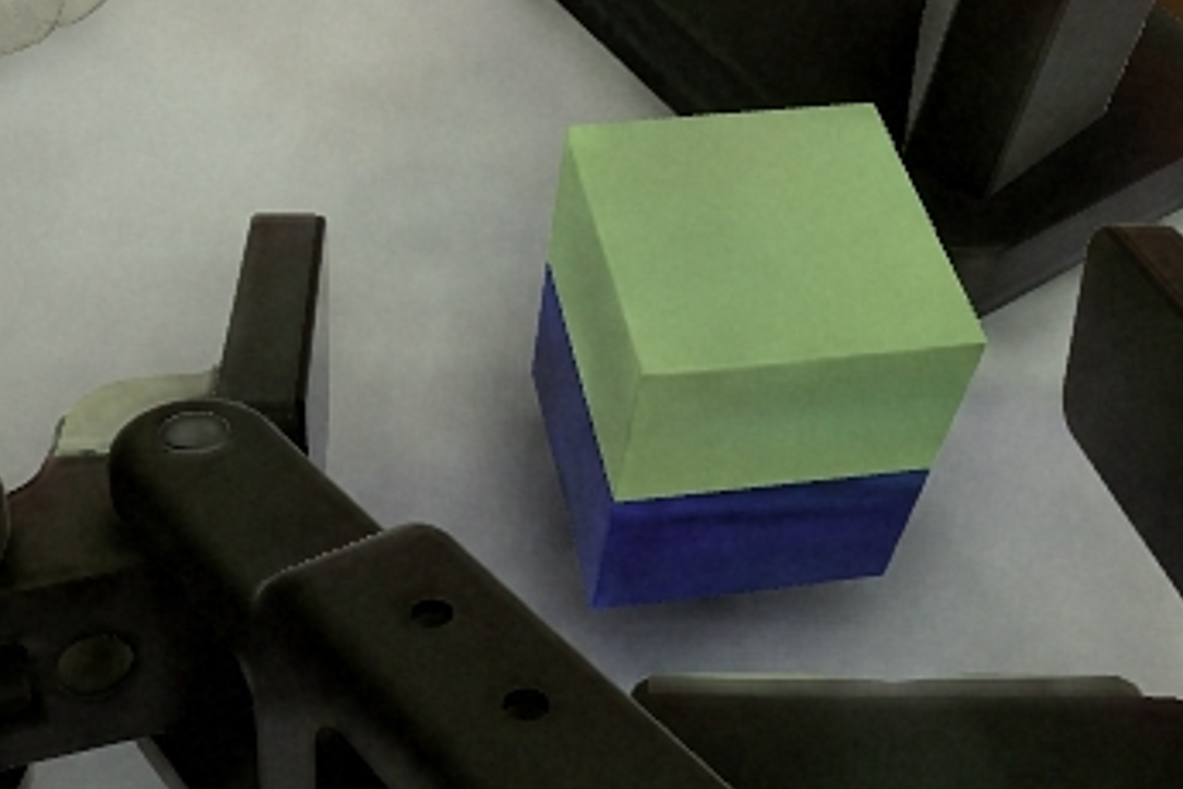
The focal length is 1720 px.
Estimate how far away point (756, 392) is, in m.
0.15
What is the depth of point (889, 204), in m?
0.16
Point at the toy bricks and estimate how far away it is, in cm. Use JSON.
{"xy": [725, 334], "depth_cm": 15.0}
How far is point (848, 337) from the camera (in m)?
0.15
